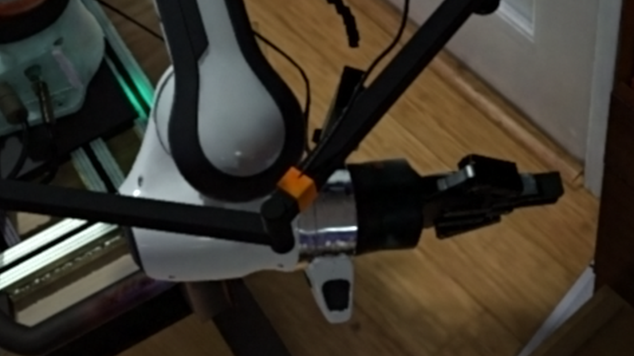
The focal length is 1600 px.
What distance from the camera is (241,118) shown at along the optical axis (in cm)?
112.3

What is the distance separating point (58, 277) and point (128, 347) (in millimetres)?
710

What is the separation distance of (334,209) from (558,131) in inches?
53.17

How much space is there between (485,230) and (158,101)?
136.2 centimetres

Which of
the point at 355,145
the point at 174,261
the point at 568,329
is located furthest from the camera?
the point at 568,329

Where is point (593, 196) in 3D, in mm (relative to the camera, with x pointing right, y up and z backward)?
(439, -29, -2532)

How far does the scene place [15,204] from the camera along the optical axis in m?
1.10

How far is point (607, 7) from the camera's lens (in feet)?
6.91

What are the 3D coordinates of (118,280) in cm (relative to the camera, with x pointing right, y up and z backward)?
(-20.5, -10.6, -165.5)

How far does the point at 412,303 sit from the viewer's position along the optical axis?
8.112 ft

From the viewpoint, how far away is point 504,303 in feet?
8.06

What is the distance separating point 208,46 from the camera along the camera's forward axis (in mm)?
1125

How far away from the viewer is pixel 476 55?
101.92 inches

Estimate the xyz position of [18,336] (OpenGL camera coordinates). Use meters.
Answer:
(-0.304, -0.161, -1.631)

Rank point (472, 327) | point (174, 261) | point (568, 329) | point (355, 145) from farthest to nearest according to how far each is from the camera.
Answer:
1. point (472, 327)
2. point (568, 329)
3. point (174, 261)
4. point (355, 145)

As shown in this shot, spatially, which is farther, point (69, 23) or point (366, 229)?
point (69, 23)

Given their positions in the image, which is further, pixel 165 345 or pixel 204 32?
pixel 165 345

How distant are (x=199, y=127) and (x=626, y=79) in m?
0.41

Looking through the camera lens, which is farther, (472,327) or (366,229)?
(472,327)

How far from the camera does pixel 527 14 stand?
94.03 inches

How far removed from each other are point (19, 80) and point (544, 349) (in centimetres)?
62.3

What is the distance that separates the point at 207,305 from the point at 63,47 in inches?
28.97

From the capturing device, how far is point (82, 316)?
1636 mm
